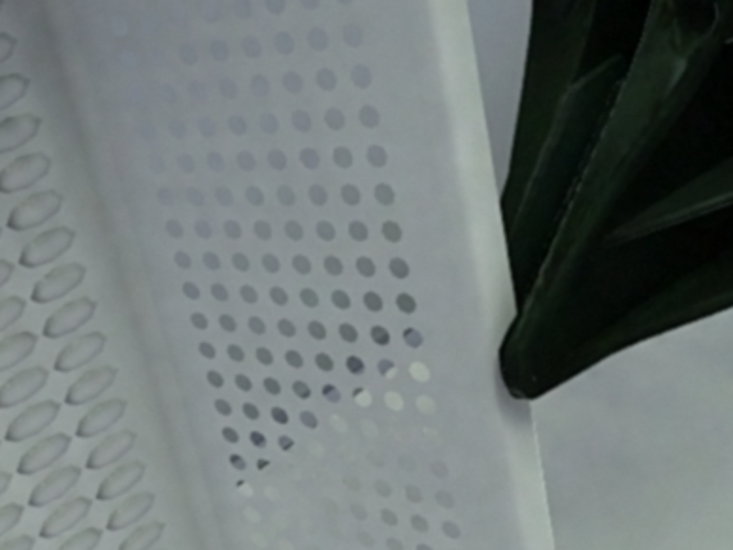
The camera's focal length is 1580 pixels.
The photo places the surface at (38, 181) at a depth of 339 mm.
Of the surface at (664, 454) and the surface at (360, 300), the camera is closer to the surface at (360, 300).
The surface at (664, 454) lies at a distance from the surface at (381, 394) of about 269 mm.
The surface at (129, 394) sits 368 mm from the camera.
